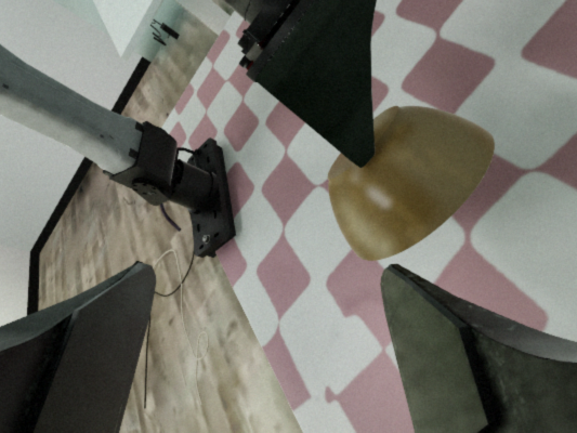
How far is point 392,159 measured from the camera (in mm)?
233

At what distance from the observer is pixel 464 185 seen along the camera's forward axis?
225 millimetres

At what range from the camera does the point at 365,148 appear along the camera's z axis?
0.23 meters

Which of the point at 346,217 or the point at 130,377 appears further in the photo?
the point at 346,217

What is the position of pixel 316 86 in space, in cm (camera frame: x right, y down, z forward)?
(1.5, -7.0, 21.1)

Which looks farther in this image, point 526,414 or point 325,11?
point 325,11

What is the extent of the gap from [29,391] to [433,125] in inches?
9.07

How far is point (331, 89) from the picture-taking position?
0.21m

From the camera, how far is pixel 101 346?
4.09 inches

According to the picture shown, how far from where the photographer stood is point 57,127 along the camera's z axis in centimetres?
41.7

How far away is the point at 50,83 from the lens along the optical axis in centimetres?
40.5

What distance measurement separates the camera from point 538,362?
2.69 inches

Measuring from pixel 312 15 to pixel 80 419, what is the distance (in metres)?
0.19

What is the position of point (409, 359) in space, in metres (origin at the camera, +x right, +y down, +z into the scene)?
(0.037, 0.044, 0.124)

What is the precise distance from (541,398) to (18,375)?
9.5 cm

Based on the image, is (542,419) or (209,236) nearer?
(542,419)

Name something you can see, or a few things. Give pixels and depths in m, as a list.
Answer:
- brown bowl (431, 188): 0.226 m

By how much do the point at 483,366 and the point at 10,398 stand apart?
3.72 inches
